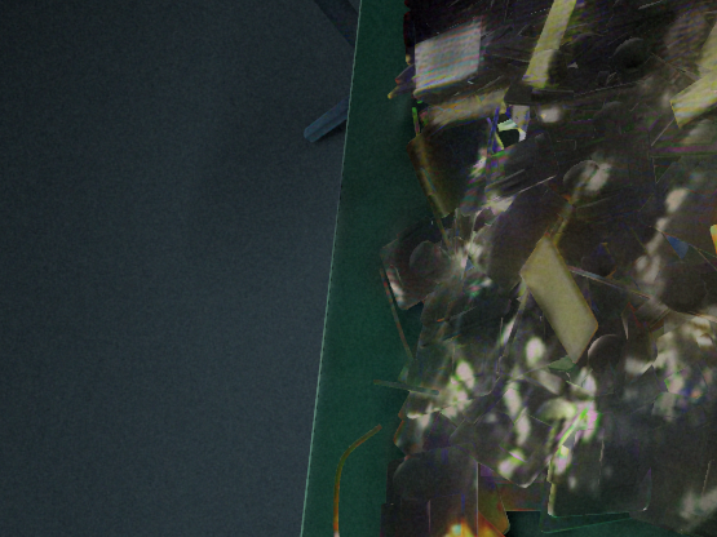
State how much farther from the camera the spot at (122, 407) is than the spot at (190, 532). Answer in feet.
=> 0.8 feet
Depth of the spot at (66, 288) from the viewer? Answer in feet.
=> 6.7 feet
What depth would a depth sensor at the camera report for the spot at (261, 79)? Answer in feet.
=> 6.7 feet
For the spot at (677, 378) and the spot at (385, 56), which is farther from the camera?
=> the spot at (385, 56)
